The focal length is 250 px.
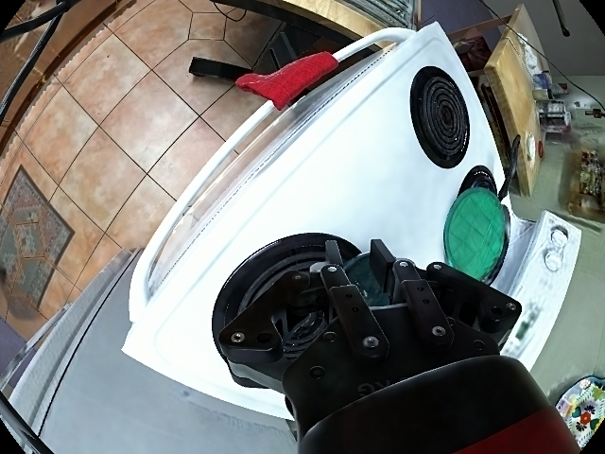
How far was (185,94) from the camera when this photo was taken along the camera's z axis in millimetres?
933

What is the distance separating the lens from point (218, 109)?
1.01m

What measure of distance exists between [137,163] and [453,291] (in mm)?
1196

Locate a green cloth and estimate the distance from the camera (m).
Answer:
(477, 228), 0.401 m

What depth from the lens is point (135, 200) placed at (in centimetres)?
94.4

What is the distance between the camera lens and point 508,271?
49.1 centimetres

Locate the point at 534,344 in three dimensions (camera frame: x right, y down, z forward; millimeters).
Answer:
(499, 253, 317)

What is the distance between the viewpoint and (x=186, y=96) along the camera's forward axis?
0.94 m

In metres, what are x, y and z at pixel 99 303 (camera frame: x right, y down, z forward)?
(-0.539, 0.202, 0.477)

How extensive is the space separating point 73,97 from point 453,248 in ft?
5.09

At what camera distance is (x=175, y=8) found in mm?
777

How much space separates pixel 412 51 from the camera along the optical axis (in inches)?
11.84

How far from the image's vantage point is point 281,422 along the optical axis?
0.64 m

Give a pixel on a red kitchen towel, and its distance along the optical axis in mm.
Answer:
(282,81), 306 mm

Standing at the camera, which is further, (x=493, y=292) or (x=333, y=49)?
(x=333, y=49)

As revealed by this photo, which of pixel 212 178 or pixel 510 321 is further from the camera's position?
pixel 212 178

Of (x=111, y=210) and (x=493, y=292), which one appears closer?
(x=493, y=292)

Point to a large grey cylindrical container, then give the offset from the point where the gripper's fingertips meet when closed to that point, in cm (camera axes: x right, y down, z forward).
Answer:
[547,122], offset (99.8, -45.8, 42.6)

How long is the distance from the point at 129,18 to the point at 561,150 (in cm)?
210.7

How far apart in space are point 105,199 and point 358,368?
1.24 m

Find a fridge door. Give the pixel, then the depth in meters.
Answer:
(69,323), 0.343 meters
